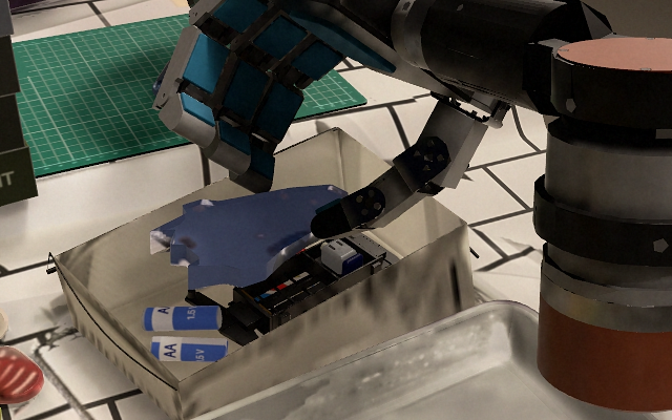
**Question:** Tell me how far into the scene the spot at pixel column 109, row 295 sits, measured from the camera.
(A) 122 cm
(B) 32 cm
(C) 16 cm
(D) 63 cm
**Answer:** (D) 63 cm

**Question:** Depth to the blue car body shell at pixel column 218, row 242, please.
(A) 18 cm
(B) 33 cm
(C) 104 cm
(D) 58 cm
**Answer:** (D) 58 cm

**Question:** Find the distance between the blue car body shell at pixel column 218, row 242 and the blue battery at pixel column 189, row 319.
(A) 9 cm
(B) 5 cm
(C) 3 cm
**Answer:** (B) 5 cm

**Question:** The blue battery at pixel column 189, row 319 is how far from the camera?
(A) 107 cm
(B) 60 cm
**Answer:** (B) 60 cm

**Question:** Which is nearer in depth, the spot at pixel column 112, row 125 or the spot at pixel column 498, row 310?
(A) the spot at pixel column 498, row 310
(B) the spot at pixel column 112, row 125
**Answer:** (A) the spot at pixel column 498, row 310

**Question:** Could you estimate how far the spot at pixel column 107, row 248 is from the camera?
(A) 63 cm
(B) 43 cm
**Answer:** (A) 63 cm

